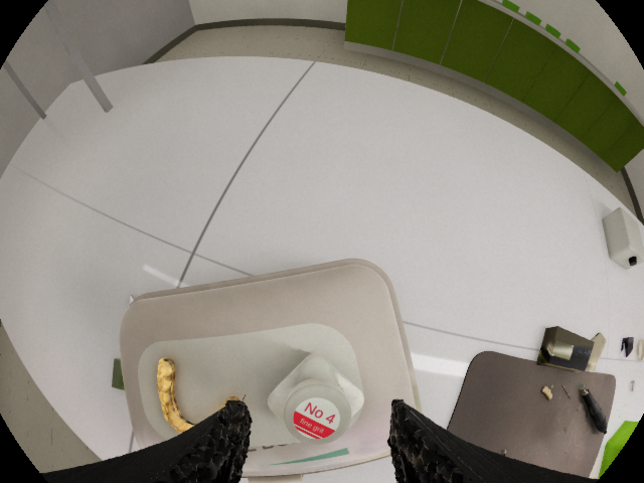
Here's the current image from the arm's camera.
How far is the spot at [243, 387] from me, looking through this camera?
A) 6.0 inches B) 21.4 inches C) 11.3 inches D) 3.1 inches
A)

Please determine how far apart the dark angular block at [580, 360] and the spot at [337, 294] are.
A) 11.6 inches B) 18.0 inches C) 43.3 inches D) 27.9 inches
B)

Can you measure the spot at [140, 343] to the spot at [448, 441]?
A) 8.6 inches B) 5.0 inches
A)

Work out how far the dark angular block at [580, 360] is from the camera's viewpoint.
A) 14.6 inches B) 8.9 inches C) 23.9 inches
B)

